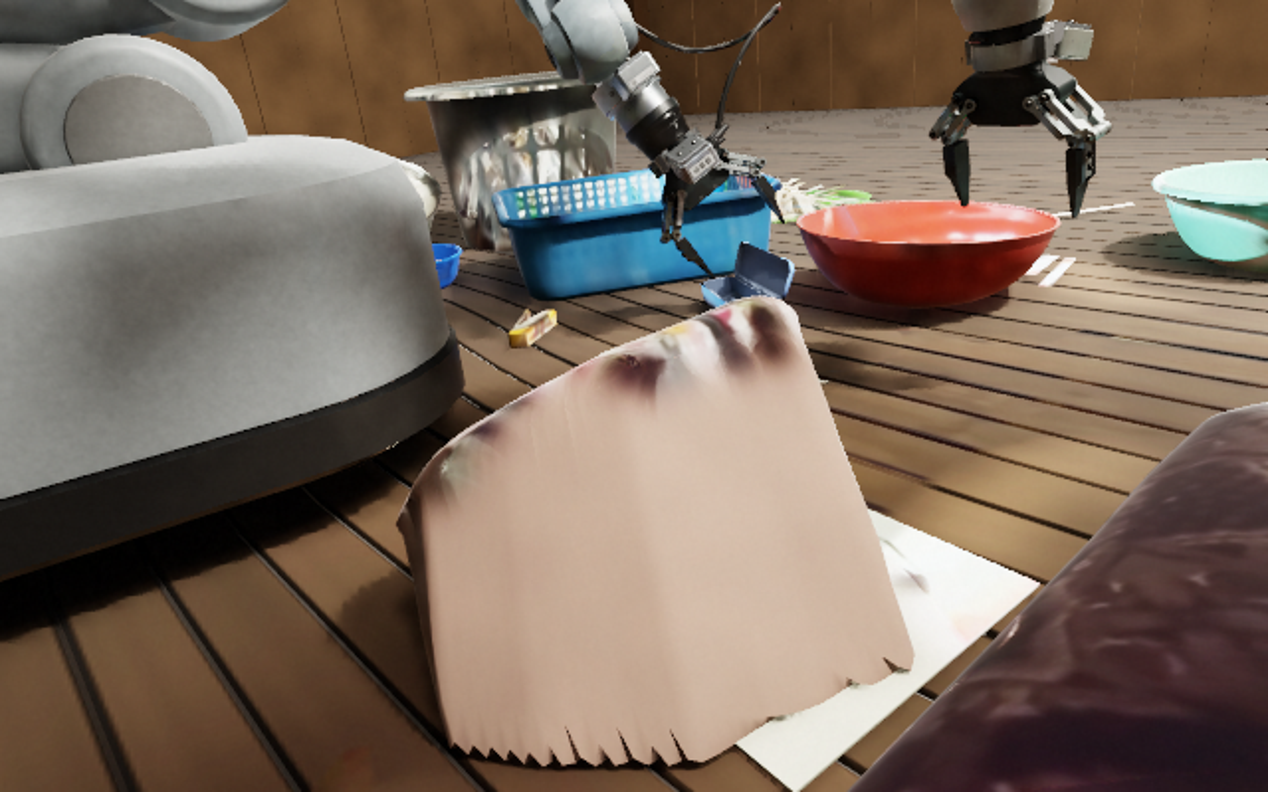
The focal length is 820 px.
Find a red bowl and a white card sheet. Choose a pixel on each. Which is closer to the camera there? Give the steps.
Red bowl: pixel (953, 272), depth ≈ 86.3 cm
White card sheet: pixel (799, 751), depth ≈ 37.6 cm
Depths: 37.6 < 86.3
Answer: white card sheet
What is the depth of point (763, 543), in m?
0.431
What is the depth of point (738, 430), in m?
0.462
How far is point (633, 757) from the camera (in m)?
0.378
